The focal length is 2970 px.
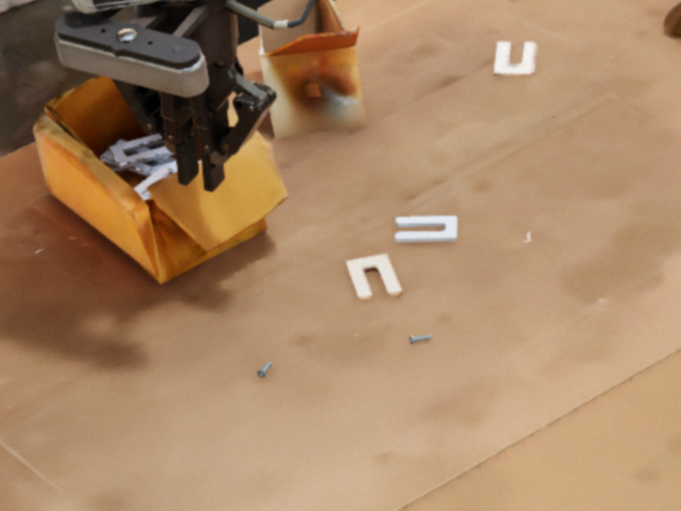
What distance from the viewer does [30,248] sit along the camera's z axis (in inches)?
95.73

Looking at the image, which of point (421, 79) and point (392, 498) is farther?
point (421, 79)

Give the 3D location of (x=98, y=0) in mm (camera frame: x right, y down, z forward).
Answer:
(-175, -185, 2155)

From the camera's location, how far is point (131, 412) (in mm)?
2255

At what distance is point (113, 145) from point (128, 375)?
288 mm

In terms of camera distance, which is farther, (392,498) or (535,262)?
(535,262)

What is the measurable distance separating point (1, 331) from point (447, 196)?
0.390m

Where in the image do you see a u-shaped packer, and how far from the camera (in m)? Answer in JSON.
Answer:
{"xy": [450, 235], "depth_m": 2.409}

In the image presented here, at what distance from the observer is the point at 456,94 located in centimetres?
258.3

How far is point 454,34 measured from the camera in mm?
2662

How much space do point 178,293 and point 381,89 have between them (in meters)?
0.328

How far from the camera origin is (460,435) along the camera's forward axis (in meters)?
2.213

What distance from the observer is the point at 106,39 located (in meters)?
2.152

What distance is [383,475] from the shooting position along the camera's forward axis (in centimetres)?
218.2

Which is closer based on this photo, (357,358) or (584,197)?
(357,358)

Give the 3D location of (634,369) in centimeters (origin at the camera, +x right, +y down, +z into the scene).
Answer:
(22.4, 8.7, 226.6)

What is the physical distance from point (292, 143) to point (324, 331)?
0.265 meters

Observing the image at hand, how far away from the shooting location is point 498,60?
261.8 centimetres
